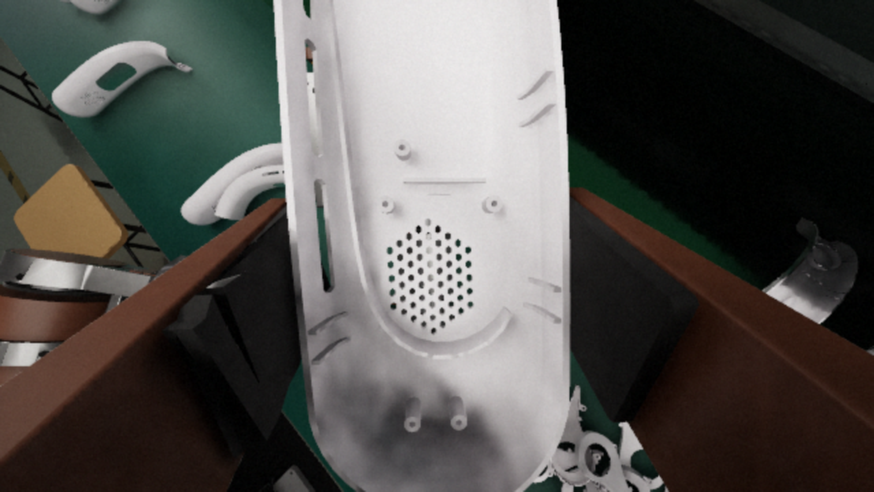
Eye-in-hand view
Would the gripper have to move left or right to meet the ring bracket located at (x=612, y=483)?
right
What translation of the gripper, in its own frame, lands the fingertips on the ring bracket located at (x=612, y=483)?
Right 0.183 metres, then down 0.321 metres, then forward 0.064 metres.
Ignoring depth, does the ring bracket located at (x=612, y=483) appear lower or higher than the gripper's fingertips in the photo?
Lower.
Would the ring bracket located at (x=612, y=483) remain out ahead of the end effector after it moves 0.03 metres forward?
Yes.
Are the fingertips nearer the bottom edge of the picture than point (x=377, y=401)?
No.
